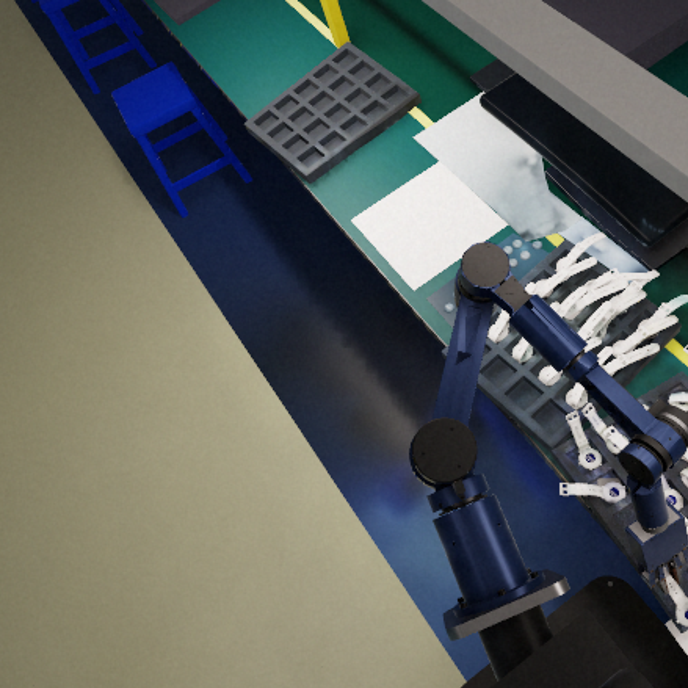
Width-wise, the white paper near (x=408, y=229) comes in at 1.0 feet.
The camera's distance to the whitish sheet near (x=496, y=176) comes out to 5.6 feet.
